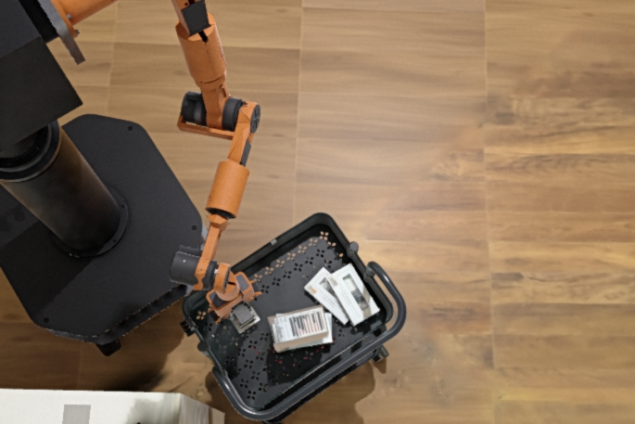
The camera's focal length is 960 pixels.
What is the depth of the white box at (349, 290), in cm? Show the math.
Actual span ~ 11.9 cm
Edges: (337, 270), (366, 319)
Span in the image = sqrt((366 - 337)**2 + (319 - 270)**2) = 57 px
Depth = focal length * actual span / span in the image = 960 * 11.9 / 57 = 200.4 cm
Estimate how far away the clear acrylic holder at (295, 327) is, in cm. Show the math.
Actual span ~ 11.1 cm
Edges: (271, 333), (326, 321)
Span in the image = sqrt((326 - 271)**2 + (333 - 321)**2) = 56 px
Depth = focal length * actual span / span in the image = 960 * 11.1 / 56 = 190.3 cm
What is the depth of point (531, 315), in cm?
272.7
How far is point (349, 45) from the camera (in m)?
2.954
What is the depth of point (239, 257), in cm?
274.2
